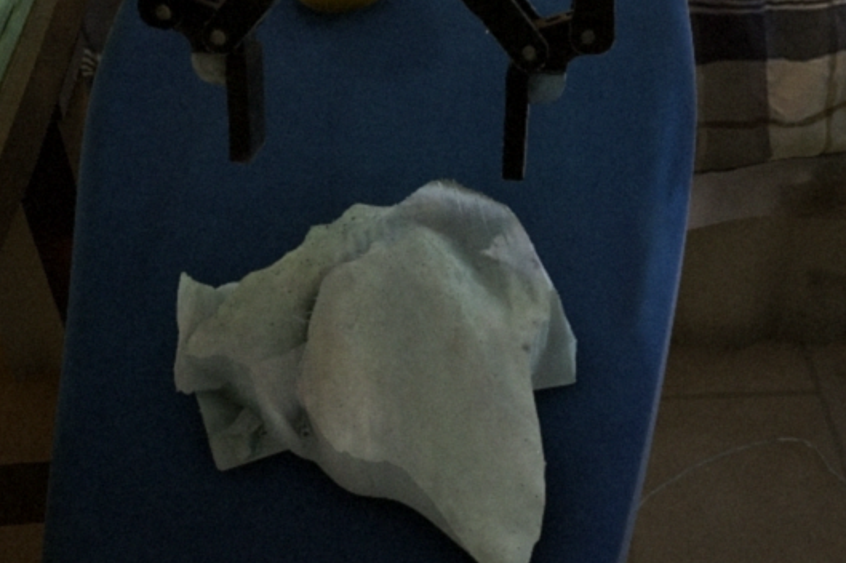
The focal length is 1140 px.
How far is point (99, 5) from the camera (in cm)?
129.1
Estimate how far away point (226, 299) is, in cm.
41.0
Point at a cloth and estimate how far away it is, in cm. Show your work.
Location: (279, 360)
Edges: (331, 478), (450, 181)
Span in the image = √((450 − 331)² + (478 − 181)²) = 320 px
Actual span ≈ 11.8 cm
Distance from the camera = focal length × actual span ÷ span in the image = 1140 × 11.8 ÷ 320 = 42.0 cm
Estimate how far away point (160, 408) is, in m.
0.43
